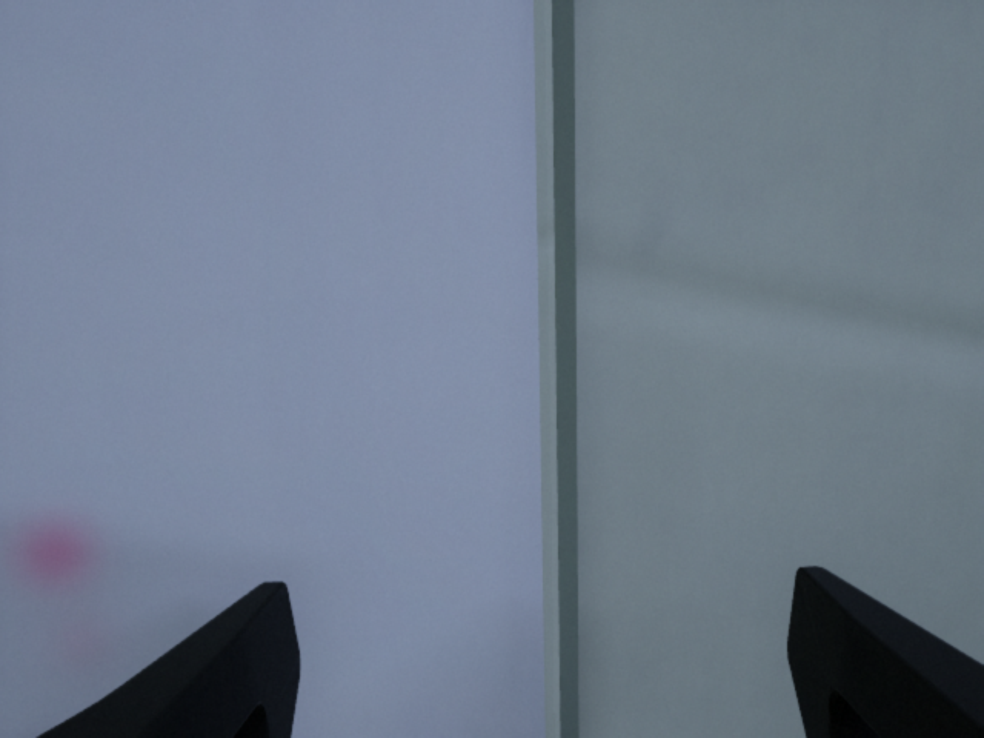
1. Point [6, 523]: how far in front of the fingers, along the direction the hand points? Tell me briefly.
Still 2.8 centimetres.
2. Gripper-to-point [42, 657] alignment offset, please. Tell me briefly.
Move 8.1 centimetres left and 3.1 centimetres down.
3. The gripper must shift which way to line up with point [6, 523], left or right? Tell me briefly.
left
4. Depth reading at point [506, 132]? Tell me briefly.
Depth: 15.0 centimetres.
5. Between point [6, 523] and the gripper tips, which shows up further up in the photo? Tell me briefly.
Point [6, 523] is further up in the photo.
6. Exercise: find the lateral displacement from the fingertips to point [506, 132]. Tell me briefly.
0.5 centimetres left or so.
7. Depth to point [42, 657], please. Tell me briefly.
Its depth is about 14.9 centimetres.
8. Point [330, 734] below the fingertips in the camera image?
Yes.
